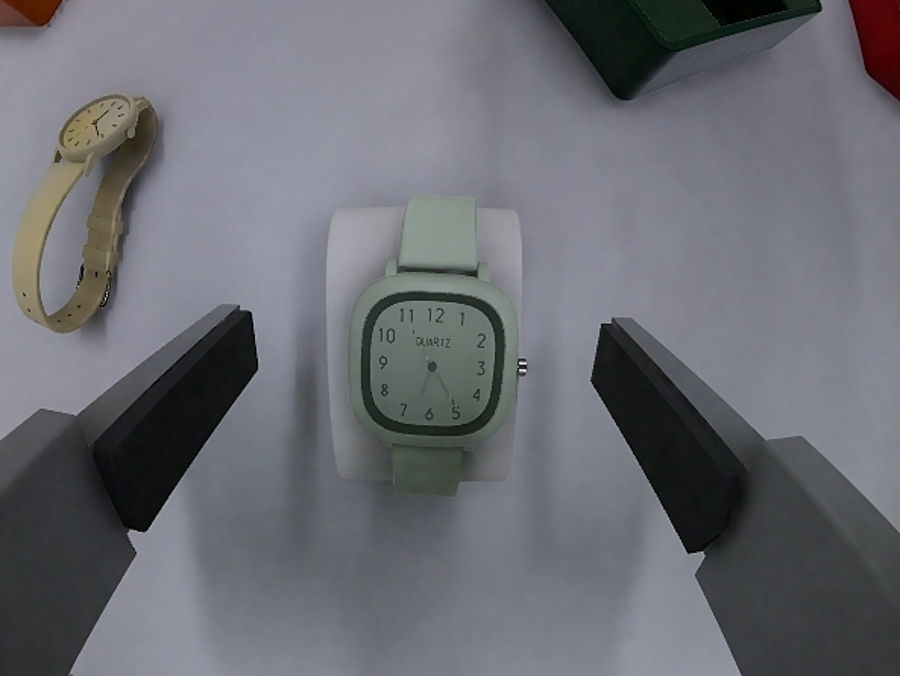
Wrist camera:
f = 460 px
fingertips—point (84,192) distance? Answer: around 0.159 metres
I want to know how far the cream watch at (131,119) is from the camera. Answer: around 0.115 metres
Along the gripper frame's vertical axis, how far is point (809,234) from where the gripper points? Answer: 0.017 metres up
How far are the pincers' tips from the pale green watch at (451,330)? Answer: around 0.008 metres
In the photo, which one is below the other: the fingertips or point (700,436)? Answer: point (700,436)
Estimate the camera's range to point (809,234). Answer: around 0.141 metres
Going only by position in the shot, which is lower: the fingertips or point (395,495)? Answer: point (395,495)
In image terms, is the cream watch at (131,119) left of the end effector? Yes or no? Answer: yes
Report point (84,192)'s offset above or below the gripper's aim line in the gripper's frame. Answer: 0.032 metres up
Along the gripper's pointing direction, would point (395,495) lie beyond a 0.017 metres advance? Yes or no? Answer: yes
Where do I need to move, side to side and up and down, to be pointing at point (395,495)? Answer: 0.011 metres left and 0.070 metres down
